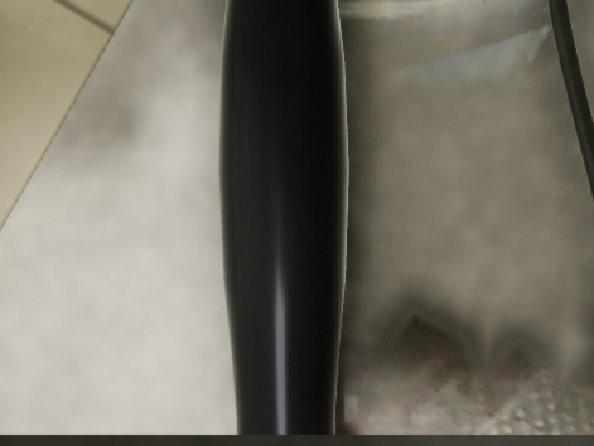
Distance from camera to the spot at (x=107, y=286): does it exceed 40 cm?

no

Distance from camera to the spot at (x=399, y=397): does it exceed 30 cm?

no

Distance from camera to the spot at (x=332, y=53): does it exceed 30 cm?

no

Distance from camera to the soldering iron located at (x=276, y=149): does it exceed 43 cm?

no

Distance from camera to the spot at (x=180, y=130): does it exceed 10 cm?

yes

